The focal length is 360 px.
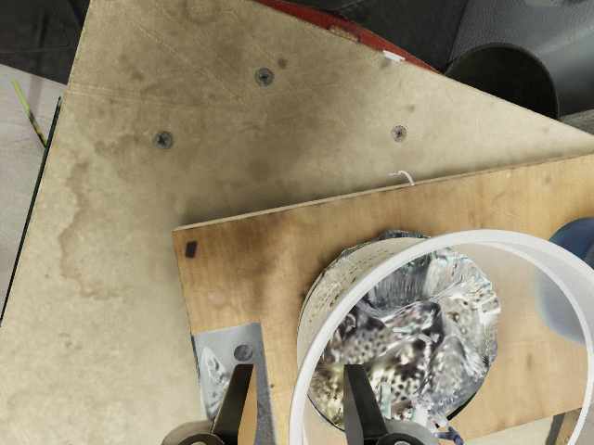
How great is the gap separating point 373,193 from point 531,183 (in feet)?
0.27

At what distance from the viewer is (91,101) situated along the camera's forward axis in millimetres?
169

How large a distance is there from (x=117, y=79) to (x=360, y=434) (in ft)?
0.57

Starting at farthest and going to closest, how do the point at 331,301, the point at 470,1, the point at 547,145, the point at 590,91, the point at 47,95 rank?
the point at 470,1
the point at 47,95
the point at 590,91
the point at 547,145
the point at 331,301

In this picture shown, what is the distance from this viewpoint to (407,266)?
158 millimetres

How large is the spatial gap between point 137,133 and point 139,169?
0.055 ft

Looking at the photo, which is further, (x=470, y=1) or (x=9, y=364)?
(x=470, y=1)

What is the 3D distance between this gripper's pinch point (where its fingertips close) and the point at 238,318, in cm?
5.2

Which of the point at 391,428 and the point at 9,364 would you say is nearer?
the point at 391,428

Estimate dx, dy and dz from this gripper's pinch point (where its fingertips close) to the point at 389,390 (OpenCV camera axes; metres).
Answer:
(0.033, 0.005, 0.011)

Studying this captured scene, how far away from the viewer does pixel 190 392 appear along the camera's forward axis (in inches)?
7.41

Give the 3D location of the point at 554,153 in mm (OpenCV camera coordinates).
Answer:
(146, -39, 206)

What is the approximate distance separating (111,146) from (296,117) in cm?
9.0

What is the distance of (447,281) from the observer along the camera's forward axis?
15.8cm

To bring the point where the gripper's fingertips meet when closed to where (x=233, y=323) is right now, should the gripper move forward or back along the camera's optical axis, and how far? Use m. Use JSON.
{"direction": "forward", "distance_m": 0.042}

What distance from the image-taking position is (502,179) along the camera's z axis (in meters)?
0.18

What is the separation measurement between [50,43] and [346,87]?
3.289ft

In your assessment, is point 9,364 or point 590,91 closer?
point 9,364

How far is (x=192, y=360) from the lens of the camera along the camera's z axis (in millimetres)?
187

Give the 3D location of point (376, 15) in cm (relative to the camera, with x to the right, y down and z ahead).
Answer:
(23.8, -62.3, 109.1)

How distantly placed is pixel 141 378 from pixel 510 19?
3.419ft

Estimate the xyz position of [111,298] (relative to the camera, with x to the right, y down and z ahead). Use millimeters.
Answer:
(-91, 37, 178)

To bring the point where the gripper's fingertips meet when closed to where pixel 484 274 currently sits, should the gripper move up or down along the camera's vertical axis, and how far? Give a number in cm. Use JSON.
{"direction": "up", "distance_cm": 3.4}

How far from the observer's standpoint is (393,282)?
159 millimetres

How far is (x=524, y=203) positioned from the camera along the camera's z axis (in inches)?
7.18

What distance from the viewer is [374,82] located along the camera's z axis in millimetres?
188

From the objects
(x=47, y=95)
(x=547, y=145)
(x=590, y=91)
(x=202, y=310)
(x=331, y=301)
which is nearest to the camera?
(x=331, y=301)
